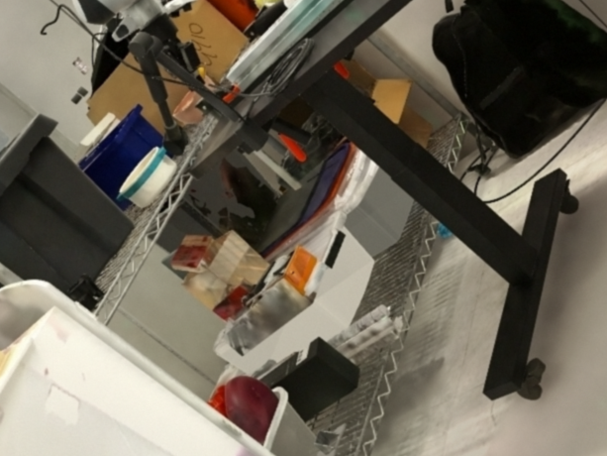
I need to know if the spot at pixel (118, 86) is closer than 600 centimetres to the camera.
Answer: Yes
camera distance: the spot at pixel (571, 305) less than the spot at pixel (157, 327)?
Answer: Yes
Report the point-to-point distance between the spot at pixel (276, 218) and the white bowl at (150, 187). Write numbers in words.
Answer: Seventy-one centimetres
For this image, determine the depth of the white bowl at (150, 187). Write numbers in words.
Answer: Two hundred nine centimetres
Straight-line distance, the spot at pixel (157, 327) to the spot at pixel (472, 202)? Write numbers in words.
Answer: One hundred fifty-four centimetres
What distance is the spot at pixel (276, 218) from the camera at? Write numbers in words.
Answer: Two hundred seventy-five centimetres
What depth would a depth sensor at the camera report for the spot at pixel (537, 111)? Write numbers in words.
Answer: Two hundred sixty centimetres
